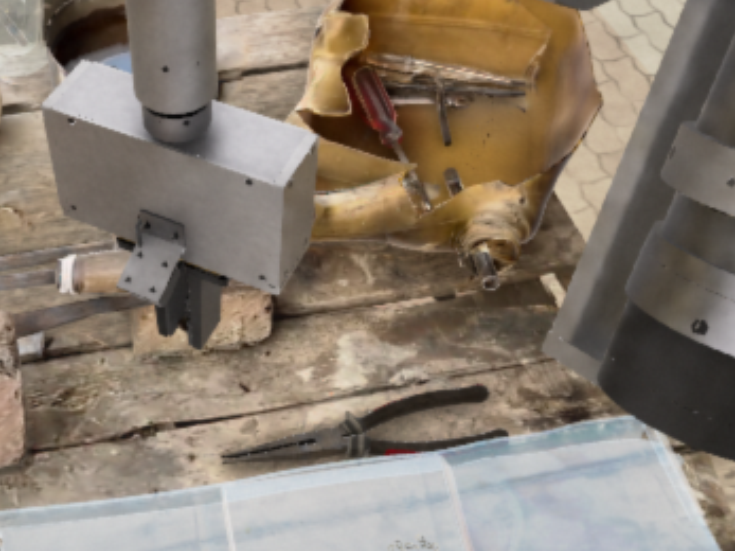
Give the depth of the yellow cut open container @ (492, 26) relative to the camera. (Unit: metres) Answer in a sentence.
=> The camera's distance to the yellow cut open container @ (492, 26) comes out to 0.999 m.
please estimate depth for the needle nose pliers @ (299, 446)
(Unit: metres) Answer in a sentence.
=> From the lens, the needle nose pliers @ (299, 446) are about 0.720 m away.
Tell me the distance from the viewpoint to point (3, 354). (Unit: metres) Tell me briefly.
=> Measured from the camera, point (3, 354) is 0.637 m away.
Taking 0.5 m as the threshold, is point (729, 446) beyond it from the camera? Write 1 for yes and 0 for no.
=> 0
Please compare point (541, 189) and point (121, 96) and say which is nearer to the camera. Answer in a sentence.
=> Between point (541, 189) and point (121, 96), the one that comes first in depth is point (121, 96).
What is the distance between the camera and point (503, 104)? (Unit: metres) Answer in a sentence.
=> As far as I can tell, point (503, 104) is 1.012 m from the camera.
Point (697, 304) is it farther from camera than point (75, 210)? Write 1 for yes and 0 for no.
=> 0
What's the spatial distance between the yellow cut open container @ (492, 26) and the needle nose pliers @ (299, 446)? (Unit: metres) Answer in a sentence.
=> The distance separating the yellow cut open container @ (492, 26) and the needle nose pliers @ (299, 446) is roughly 0.475 m.
